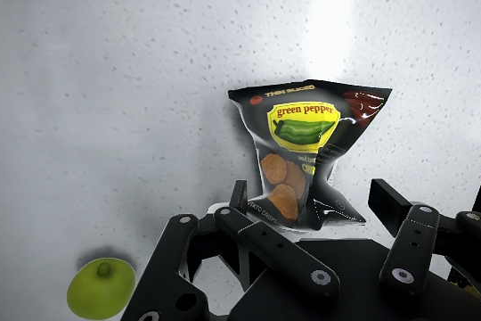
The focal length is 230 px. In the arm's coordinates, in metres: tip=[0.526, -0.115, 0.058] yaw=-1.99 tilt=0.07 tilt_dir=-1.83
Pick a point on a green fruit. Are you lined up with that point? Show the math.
Green fruit: at (102, 290)
Spot straight below the gripper: (290, 156)
Offset right in the picture ≈ -0.184 m
Offset up in the picture ≈ -0.111 m
Picture right, in the arm's axes = (cos(yaw), sin(yaw)) = (cos(-1.99), sin(-1.99)) = (-0.407, -0.913)
Picture up, in the arm's axes = (-sin(yaw), cos(yaw)) = (0.913, -0.407)
Move = offset right × picture right + offset up × picture up = -0.184 × (-0.407, -0.913) + (-0.111) × (0.913, -0.407) = (-0.026, 0.213) m
Goal = tip + move = (0.526, -0.115) + (-0.026, 0.213) = (0.500, 0.098) m
Distance to move = √((-0.026)² + 0.213²) = 0.215 m
Lined up (within 0.02 m)? 0.215 ≥ 0.02, so no
